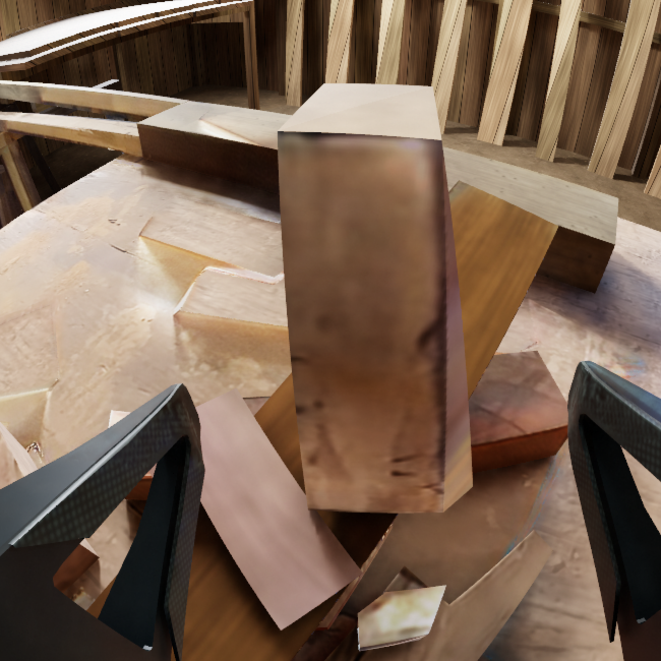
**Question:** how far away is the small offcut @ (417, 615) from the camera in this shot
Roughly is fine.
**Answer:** 7 inches

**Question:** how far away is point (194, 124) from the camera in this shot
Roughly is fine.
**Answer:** 23 inches

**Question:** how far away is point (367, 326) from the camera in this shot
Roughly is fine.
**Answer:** 4 inches

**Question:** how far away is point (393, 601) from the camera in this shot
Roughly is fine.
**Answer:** 7 inches

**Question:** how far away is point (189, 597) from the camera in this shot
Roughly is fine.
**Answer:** 7 inches

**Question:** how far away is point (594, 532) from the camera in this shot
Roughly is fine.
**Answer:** 3 inches

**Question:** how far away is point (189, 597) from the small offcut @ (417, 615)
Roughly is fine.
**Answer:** 4 inches

